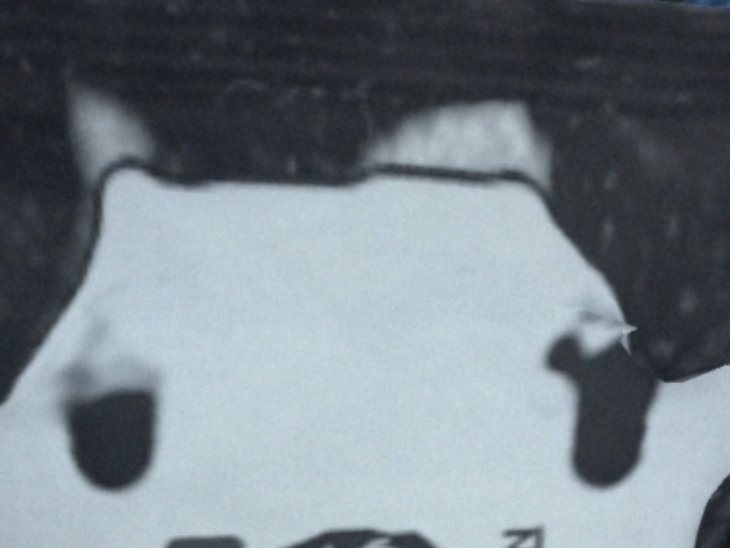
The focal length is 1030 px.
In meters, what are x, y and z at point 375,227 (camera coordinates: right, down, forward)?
(0.001, -0.003, 0.077)

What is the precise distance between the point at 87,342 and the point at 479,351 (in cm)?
2.8

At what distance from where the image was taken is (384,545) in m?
0.079

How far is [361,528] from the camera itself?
78mm

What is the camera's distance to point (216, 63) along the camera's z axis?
78 millimetres

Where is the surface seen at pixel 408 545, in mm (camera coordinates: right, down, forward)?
(3, 21, 79)

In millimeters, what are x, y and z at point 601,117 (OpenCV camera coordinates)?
(18, -12, 79)

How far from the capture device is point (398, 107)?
7.9 cm

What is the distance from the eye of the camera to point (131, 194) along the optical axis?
0.075m

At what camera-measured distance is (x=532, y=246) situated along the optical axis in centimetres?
7.8

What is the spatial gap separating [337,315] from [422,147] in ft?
0.048

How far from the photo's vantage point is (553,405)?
0.256 ft

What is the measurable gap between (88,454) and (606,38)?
0.160 ft

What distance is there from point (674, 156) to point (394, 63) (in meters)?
0.023

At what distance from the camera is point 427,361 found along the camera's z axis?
7.6 cm

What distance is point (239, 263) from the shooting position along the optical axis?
0.246 feet

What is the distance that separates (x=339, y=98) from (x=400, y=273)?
0.047 ft
